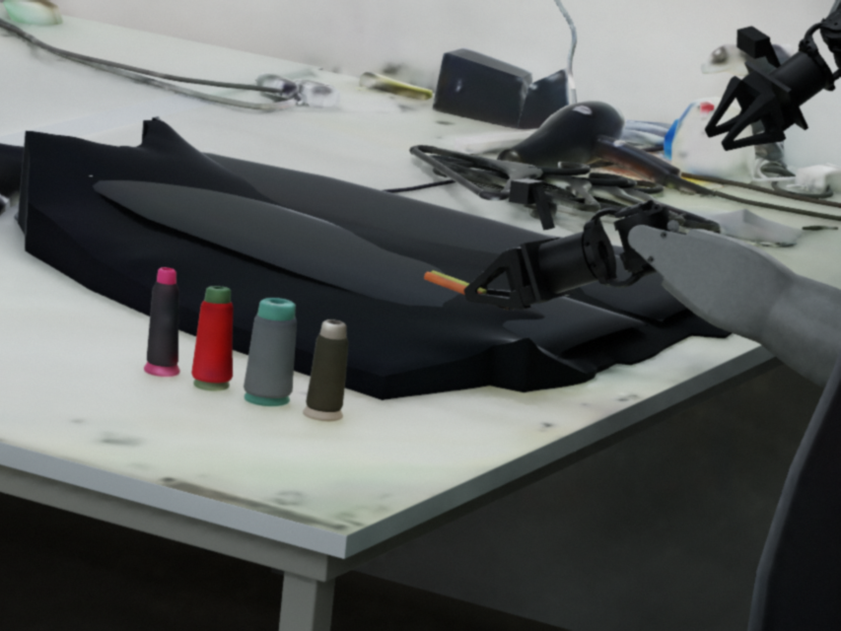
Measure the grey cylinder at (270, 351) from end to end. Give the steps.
Real size: about 11.9 cm
Endpoints: (266, 406), (274, 297)
Size in the image = sqrt((274 - 266)^2 + (406 - 297)^2) = 109 px
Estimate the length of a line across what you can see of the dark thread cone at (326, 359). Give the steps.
Real size: about 11.0 cm
Endpoints: (322, 420), (330, 319)
Size in the image = sqrt((330 - 322)^2 + (420 - 319)^2) = 101 px
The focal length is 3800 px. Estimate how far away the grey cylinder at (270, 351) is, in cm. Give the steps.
Distance = focal length * real size / size in the image = 3800 * 11.9 / 109 = 414.9 cm
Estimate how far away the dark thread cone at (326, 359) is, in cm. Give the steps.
Distance = focal length * real size / size in the image = 3800 * 11.0 / 101 = 413.9 cm
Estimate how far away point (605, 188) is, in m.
5.23
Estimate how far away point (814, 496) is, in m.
3.50
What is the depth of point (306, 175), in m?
4.95
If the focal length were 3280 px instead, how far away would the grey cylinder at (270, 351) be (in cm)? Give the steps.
Distance = focal length * real size / size in the image = 3280 * 11.9 / 109 = 358.1 cm
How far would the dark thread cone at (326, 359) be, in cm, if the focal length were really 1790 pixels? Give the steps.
Distance = focal length * real size / size in the image = 1790 * 11.0 / 101 = 195.0 cm
